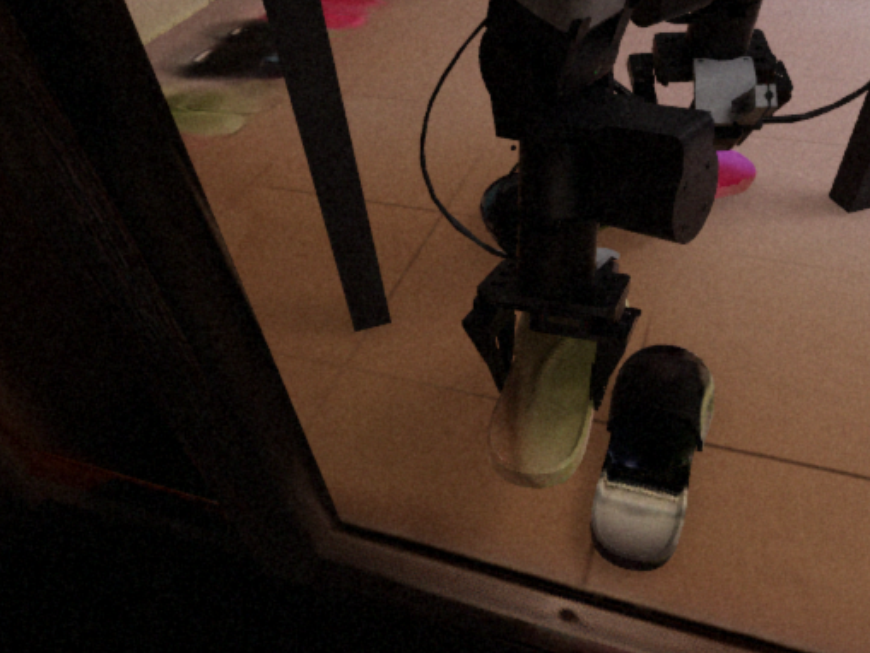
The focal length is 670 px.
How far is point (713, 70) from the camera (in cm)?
58.2
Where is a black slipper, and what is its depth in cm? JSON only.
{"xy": [676, 385], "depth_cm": 59.9}
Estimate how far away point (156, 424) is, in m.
0.466
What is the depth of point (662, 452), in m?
0.598
